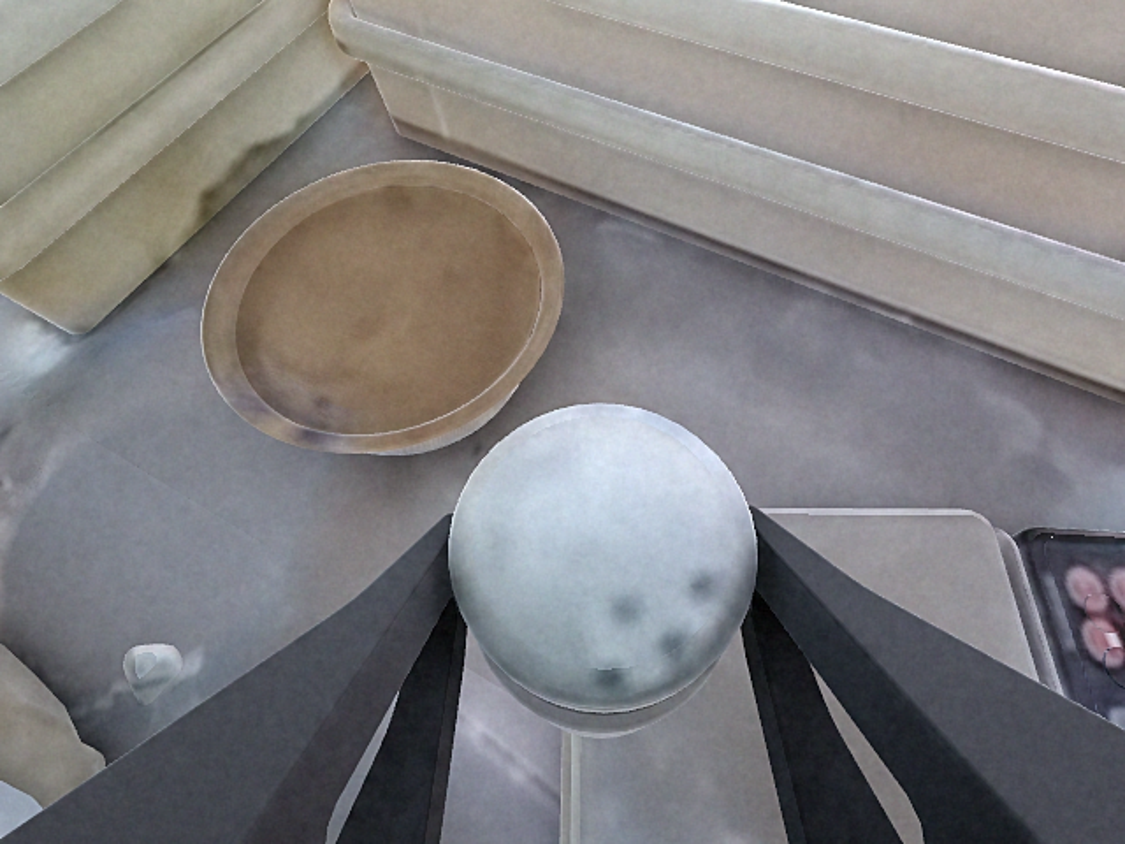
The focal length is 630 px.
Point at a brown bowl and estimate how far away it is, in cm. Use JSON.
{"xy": [542, 241], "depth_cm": 27.4}
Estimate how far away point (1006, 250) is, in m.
0.236
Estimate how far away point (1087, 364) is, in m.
0.273
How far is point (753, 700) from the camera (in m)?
0.201
